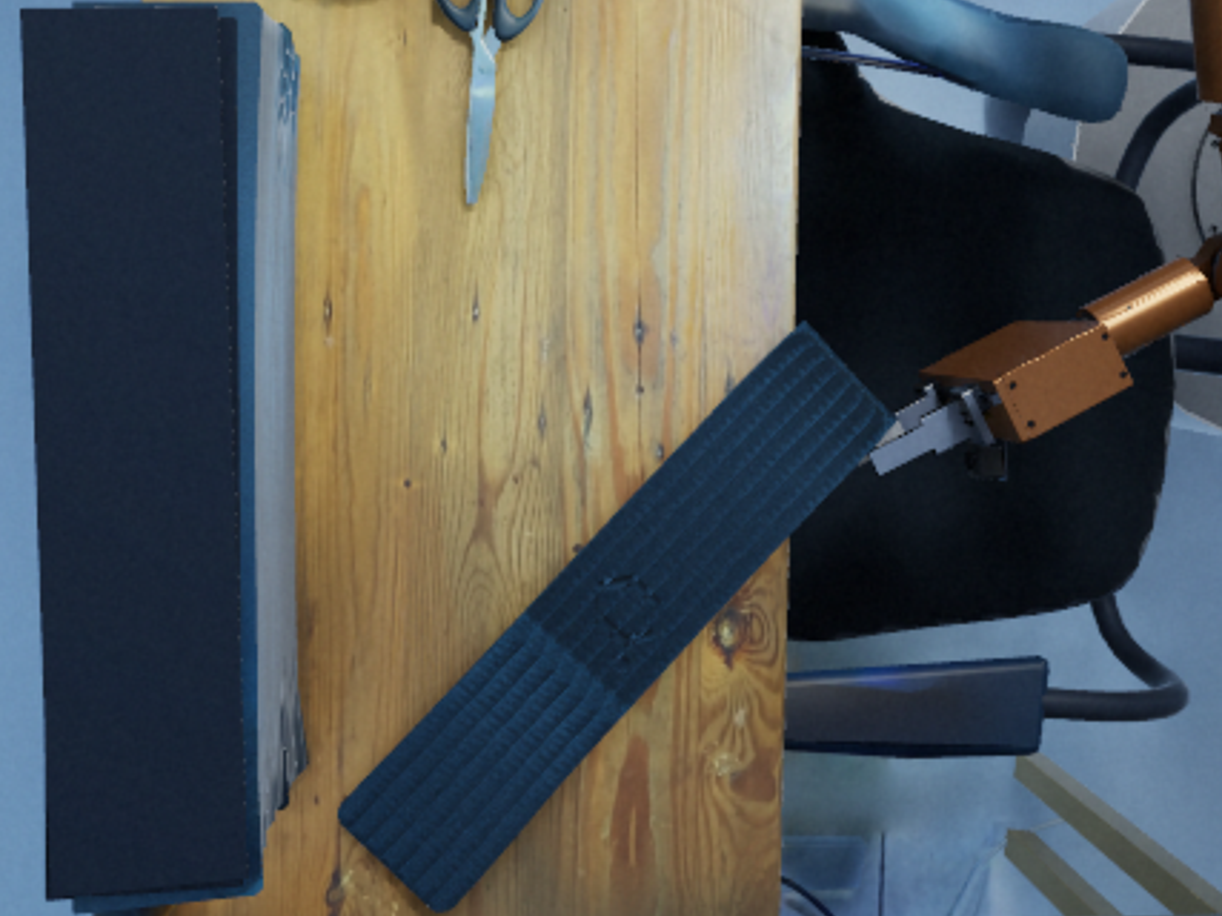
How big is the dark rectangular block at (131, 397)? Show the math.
True size ≈ 42.9 cm
Edges: (118, 8), (149, 889)
Size in the image = √((149 − 118)² + (889 − 8)²) = 882 px
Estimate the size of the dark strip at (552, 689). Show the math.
True size ≈ 42.8 cm
Edges: (386, 866), (852, 373)
Size in the image = √((852 − 386)² + (866 − 373)²) = 678 px
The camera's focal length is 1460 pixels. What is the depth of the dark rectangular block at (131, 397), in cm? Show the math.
Distance = focal length × true size / size in the image = 1460 × 42.9 / 882 = 71.0 cm
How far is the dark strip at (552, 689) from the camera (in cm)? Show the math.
Distance = focal length × true size / size in the image = 1460 × 42.8 / 678 = 92.2 cm
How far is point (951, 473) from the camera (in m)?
1.265
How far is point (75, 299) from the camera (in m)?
0.710
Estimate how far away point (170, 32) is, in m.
0.718
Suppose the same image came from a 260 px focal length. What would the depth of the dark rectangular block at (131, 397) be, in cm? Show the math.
Distance = focal length × true size / size in the image = 260 × 42.9 / 882 = 12.6 cm
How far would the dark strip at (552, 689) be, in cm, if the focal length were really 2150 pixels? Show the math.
Distance = focal length × true size / size in the image = 2150 × 42.8 / 678 = 135.7 cm
